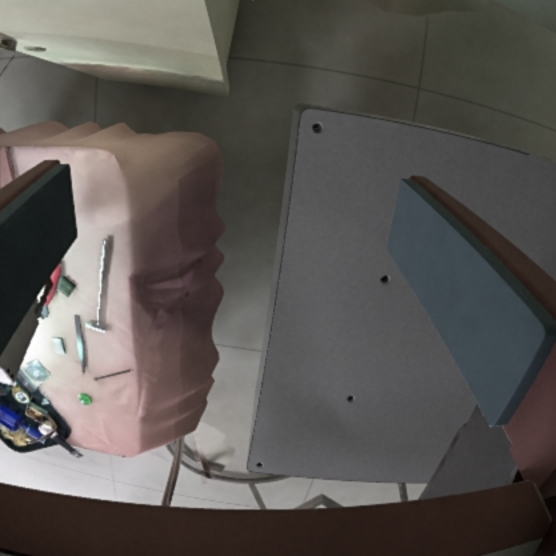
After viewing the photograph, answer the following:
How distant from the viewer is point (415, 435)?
2.026 feet

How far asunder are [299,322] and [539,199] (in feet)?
1.136

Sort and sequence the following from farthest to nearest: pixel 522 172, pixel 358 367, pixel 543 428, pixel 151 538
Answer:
1. pixel 358 367
2. pixel 522 172
3. pixel 543 428
4. pixel 151 538

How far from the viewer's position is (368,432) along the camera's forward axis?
614 mm

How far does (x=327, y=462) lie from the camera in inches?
25.30

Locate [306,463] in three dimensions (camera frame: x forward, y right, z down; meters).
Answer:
(0.644, 0.051, 0.298)

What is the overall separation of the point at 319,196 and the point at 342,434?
362 mm

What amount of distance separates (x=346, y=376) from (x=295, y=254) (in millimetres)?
193

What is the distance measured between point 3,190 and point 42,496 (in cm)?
6.8

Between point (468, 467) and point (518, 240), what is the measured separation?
1.066 feet

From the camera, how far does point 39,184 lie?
0.074m

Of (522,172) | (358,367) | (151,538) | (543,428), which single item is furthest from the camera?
(358,367)

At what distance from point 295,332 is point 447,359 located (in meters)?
0.220

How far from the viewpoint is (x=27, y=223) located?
6.8 centimetres

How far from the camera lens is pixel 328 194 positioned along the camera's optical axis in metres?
0.465

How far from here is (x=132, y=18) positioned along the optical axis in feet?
0.762

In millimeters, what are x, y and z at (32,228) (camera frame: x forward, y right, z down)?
(70, -46, -10)

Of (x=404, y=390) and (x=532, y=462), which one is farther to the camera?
(x=404, y=390)

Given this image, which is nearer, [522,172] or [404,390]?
[522,172]

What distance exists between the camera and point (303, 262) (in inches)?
19.65

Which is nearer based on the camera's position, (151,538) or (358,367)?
(151,538)

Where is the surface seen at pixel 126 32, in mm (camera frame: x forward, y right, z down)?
(281, -114, -195)

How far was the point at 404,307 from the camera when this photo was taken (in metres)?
0.523
